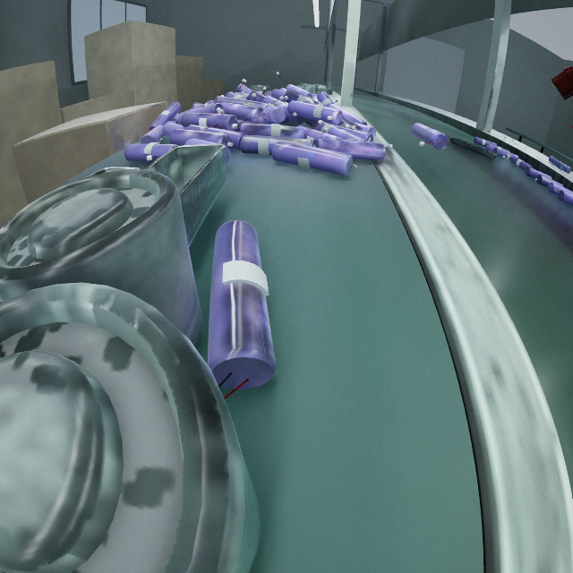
Question: Tell me the distance from the viewpoint to the spot at pixel 163,203.
Answer: roughly 5.7 cm

Question: What depth does the camera see the spot at pixel 417,14 at?
Answer: roughly 109.5 cm

Question: Tell me if the spot at pixel 564,167 is beyond 20 cm from the camera. Write 1 for yes and 0 for no.
Answer: 1

Question: Looking at this photo, what's the depth of the spot at pixel 316,132?
Answer: roughly 27.7 cm

Question: Next, the distance between the spot at pixel 417,14 and the spot at pixel 163,203.
Answer: roughly 211.5 cm

Question: What is the distance between the camera and the spot at pixel 460,180?
Answer: roughly 26.9 cm

